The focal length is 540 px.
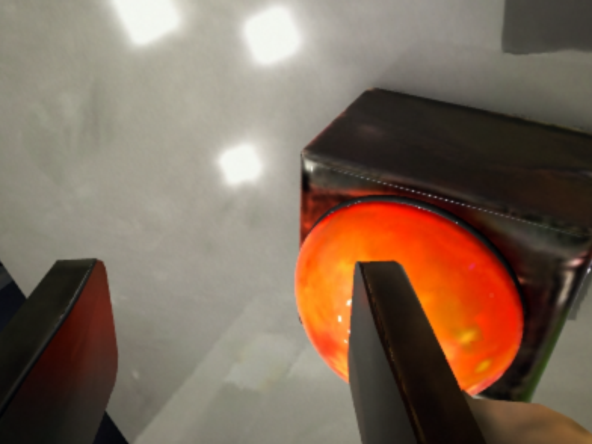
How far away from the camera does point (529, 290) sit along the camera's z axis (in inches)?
7.73

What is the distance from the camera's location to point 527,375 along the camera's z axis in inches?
8.62

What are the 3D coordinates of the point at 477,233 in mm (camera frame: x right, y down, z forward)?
(62, 4, 190)

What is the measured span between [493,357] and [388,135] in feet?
0.309

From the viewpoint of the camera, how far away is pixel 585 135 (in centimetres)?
22.9

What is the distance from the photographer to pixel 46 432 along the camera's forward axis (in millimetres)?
59

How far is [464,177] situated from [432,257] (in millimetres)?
38

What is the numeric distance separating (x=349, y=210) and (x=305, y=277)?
30 millimetres

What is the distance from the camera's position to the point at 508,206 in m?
0.188

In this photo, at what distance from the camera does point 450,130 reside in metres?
0.231

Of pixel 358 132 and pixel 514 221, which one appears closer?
pixel 514 221

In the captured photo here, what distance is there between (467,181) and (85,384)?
16.1 cm

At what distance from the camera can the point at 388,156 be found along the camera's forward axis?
0.700 feet

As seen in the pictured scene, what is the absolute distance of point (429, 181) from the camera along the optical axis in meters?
0.199

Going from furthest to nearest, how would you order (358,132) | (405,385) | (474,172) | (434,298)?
(358,132) > (474,172) > (434,298) > (405,385)

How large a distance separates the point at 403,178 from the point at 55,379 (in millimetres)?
158

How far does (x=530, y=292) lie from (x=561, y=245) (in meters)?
0.023

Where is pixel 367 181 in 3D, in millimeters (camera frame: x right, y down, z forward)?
(26, -15, 202)

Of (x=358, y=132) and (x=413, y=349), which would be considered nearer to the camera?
(x=413, y=349)

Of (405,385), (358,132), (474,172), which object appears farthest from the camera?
(358,132)

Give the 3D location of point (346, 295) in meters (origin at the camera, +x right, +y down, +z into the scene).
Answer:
(0.017, 0.025, 0.190)

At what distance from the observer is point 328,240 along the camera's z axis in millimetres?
202

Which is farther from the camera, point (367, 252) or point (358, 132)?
point (358, 132)
